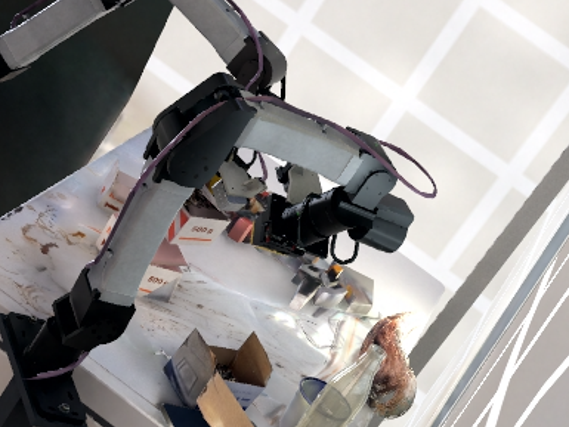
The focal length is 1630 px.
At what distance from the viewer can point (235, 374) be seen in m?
2.38

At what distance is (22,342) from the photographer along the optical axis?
2.14 metres

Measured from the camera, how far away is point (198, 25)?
2.39 meters

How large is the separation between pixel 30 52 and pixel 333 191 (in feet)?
2.09

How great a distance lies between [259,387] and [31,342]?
0.35 metres

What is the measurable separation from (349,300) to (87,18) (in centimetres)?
74.1

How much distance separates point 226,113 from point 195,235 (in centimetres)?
55.4

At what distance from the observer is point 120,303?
2.07 meters

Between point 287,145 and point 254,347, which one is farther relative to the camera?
point 254,347

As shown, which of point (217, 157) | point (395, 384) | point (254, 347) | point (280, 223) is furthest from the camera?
point (395, 384)

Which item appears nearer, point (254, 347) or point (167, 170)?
point (167, 170)

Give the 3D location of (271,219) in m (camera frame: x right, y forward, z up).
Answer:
(-0.018, 2.160, -0.008)

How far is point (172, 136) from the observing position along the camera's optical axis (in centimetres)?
196.5

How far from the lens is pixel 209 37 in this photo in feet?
7.83

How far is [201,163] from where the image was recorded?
1.96m

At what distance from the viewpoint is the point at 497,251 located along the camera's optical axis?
318.3 centimetres

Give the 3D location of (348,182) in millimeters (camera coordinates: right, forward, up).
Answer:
(80, 2058, 39)
